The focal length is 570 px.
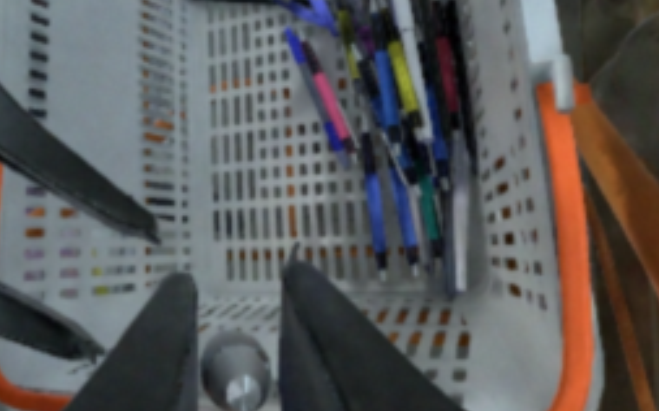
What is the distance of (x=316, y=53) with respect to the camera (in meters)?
0.521

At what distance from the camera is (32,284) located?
1.206 feet

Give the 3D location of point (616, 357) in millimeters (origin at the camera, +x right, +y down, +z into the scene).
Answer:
(379, 202, 905)

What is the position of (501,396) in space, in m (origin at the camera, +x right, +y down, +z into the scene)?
(0.075, 0.086, 0.294)

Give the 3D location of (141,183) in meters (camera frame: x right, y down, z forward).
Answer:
(-0.165, -0.019, 0.474)

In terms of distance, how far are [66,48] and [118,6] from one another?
0.079m

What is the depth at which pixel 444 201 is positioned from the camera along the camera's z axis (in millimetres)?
470

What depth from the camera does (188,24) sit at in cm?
55.2

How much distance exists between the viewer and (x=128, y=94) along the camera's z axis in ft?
1.526

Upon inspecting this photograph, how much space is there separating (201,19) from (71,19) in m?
0.171

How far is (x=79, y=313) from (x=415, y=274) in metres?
0.262

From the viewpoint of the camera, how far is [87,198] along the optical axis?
10.0cm

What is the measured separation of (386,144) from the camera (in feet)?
1.584

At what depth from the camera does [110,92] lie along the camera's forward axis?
445 millimetres

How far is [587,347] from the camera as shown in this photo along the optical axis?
0.249 m
